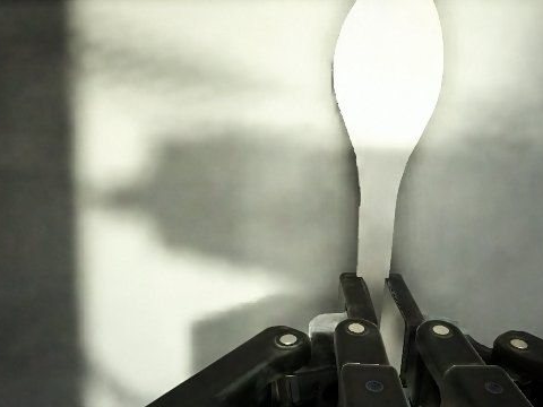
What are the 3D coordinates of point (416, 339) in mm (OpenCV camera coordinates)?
(38, 36, 121)

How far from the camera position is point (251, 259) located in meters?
0.17

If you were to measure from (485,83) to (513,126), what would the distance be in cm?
1.8

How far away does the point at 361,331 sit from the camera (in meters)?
0.12

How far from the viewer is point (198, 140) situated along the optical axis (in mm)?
159

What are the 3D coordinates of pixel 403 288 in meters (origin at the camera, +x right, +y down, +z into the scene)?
(0.043, 0.028, 0.150)

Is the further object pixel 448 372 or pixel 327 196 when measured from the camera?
pixel 327 196

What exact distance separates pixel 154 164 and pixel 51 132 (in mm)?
35

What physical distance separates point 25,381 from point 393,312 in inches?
5.59

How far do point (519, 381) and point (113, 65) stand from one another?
147 millimetres

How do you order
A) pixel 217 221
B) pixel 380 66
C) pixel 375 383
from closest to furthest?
1. pixel 375 383
2. pixel 380 66
3. pixel 217 221

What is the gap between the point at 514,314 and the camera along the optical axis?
0.562ft

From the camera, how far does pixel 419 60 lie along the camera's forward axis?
142 mm

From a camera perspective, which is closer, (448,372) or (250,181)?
(448,372)

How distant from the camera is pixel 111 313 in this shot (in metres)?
0.18

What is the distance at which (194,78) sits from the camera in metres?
0.15

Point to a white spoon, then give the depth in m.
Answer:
[394,52], 0.143 m

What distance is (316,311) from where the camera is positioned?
0.17 m
